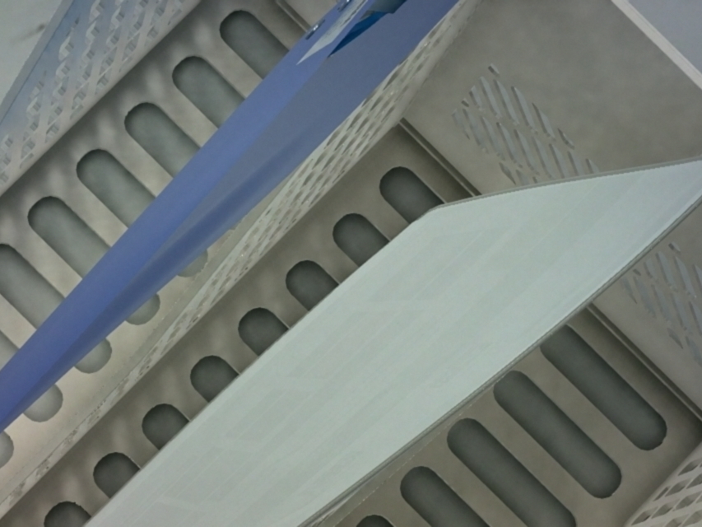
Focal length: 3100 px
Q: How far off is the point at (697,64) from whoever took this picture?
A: 1.144 m
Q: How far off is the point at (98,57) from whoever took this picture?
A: 1.019 m
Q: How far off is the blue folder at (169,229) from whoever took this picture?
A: 0.745 m
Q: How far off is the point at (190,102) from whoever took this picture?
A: 1.113 m
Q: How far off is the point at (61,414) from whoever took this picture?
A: 1.091 m
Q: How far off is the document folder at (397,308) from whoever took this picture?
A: 0.983 m
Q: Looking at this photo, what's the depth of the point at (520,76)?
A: 0.973 m
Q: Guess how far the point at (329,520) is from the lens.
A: 0.985 m
